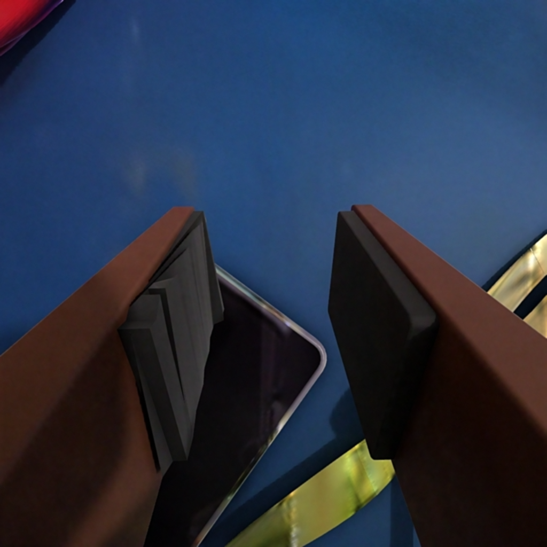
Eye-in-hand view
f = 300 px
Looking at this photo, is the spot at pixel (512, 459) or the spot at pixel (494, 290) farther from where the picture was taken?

spot at pixel (494, 290)

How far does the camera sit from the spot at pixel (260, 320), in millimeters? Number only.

124

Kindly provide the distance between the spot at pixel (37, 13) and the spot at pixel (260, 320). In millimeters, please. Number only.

169

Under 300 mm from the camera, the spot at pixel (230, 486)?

yes

